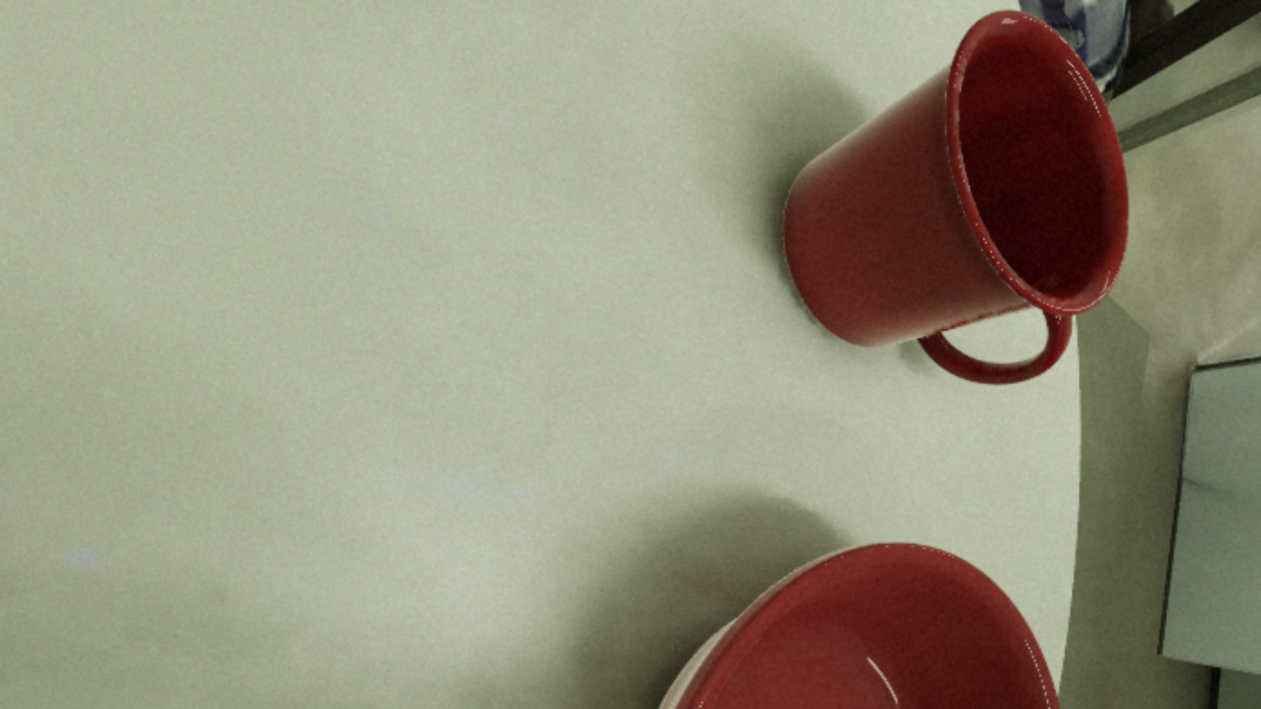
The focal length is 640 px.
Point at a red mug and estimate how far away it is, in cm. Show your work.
Pixel: (1016, 177)
Endpoints: (883, 110), (1072, 335)
Size in pixels = √((1072 − 883)² + (335 − 110)²) = 294 px
Physical size ≈ 9.9 cm
Depth = focal length × physical size / size in pixels = 640 × 9.9 / 294 = 21.6 cm
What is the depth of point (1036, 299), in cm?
18.4
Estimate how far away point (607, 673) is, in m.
0.197
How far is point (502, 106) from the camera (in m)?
0.193
